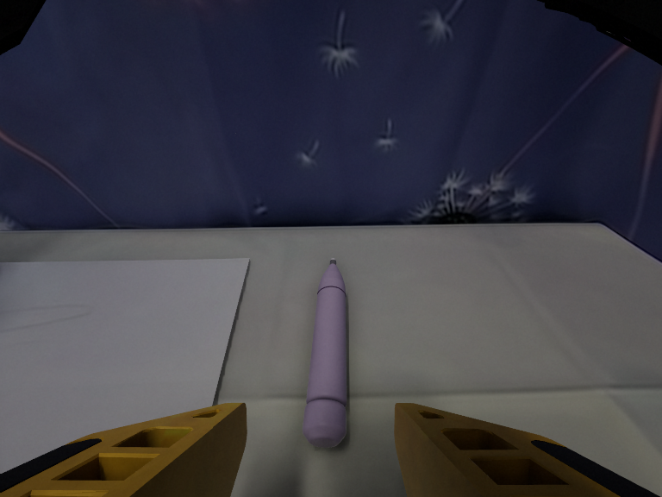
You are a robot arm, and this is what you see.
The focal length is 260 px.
Which sits in front relative to the camera, the point at x=138, y=418 or the point at x=370, y=229?
Between the point at x=138, y=418 and the point at x=370, y=229, the one closer to the camera is the point at x=138, y=418.
Estimate depth: the light purple tapered cylinder at x=330, y=367. Answer in metres.
From the viewpoint of this photo, the light purple tapered cylinder at x=330, y=367 is 0.141 m away.
Please compute the straight-line distance between the point at x=234, y=476 and the light purple tapered cylinder at x=330, y=367. Answer in metres.
Between the point at x=234, y=476 and the light purple tapered cylinder at x=330, y=367, the distance is 0.074 m.
Checking: how far is the point at x=128, y=353 from my camera right now (metres)?
The depth of the point at x=128, y=353 is 0.167 m.
How far does the camera sit from the point at x=527, y=418 (metres)?
Along the camera's viewing axis, the point at x=527, y=418 is 0.143 m out.
Answer this for the image: the point at x=296, y=478 closer to the camera than the point at x=476, y=392?
yes
Give the depth of the point at x=234, y=476 relative to the camera. Answer in metres.
Seen from the camera, the point at x=234, y=476 lies at a depth of 0.072 m.
